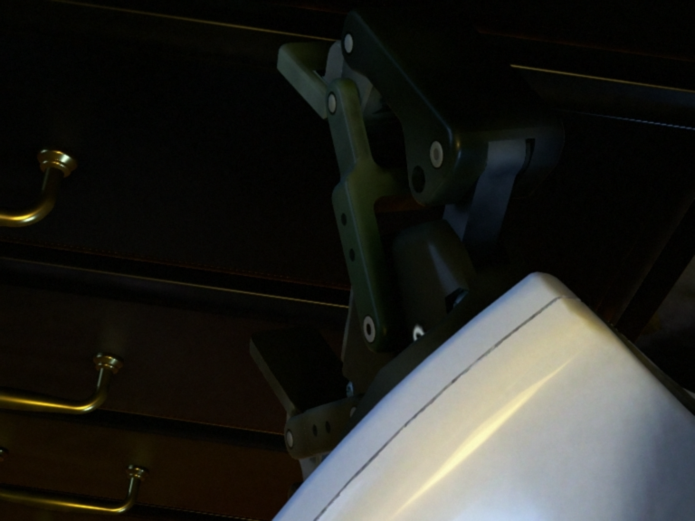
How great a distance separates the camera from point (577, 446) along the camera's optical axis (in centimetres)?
19.2

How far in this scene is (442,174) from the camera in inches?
10.94

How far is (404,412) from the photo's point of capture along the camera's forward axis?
19.5cm

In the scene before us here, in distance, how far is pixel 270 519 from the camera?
3.233 feet

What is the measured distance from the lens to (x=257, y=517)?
985mm

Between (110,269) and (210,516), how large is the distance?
419 mm

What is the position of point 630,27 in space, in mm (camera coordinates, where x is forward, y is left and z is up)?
(415, -87, 72)

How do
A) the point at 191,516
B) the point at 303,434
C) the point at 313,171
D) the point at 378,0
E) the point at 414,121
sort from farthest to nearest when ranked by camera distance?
the point at 191,516, the point at 313,171, the point at 378,0, the point at 303,434, the point at 414,121

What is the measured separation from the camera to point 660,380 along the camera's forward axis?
197 mm

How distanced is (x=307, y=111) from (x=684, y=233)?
0.17 metres

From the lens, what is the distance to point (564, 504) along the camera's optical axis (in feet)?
0.64

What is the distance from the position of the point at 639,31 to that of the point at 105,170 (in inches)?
9.02

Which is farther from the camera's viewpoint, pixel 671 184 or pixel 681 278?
pixel 681 278

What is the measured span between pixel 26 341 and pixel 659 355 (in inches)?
33.94

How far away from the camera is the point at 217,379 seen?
2.401 feet

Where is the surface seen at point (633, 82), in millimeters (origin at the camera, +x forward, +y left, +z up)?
(455, -96, 60)

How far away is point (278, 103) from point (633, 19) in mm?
134

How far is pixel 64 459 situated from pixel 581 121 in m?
0.55

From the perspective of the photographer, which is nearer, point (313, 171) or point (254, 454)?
point (313, 171)

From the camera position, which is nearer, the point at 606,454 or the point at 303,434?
the point at 606,454

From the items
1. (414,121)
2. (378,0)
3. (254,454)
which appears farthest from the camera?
(254,454)

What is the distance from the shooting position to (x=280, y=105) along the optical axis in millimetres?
484

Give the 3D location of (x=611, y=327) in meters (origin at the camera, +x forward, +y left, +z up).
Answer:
(0.200, -0.039, -0.010)
